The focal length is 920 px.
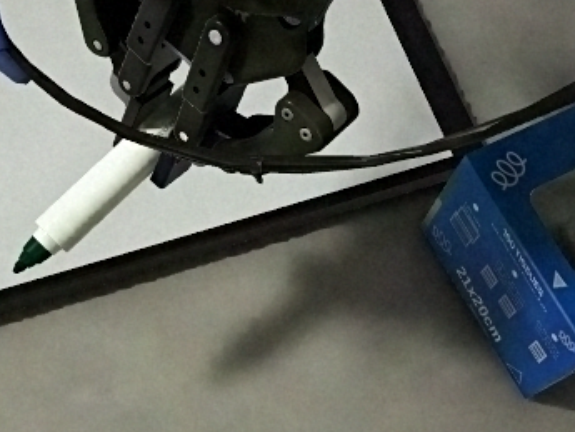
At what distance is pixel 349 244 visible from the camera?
543mm

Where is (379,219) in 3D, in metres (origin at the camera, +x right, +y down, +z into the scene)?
(0.055, 0.002, 0.552)

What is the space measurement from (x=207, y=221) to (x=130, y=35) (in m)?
0.181

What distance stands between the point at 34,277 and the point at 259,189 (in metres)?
0.134

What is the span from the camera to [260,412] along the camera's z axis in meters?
0.495

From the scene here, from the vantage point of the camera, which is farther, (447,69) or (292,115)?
(447,69)

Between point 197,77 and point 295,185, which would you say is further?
point 295,185

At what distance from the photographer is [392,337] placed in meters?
0.522

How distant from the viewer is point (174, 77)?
55.8 centimetres

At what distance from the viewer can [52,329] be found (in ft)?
1.642

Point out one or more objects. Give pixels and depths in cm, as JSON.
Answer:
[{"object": "marker", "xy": [85, 199], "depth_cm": 39.2}]

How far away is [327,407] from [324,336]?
0.041 meters

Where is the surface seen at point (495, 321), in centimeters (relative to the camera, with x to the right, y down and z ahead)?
(11.7, 5.9, 50.9)

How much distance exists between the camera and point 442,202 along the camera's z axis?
1.684ft

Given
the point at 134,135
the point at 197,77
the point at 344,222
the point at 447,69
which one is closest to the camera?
the point at 134,135

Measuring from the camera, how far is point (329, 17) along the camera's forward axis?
1.931 ft

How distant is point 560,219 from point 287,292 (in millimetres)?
158

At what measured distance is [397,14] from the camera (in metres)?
0.595
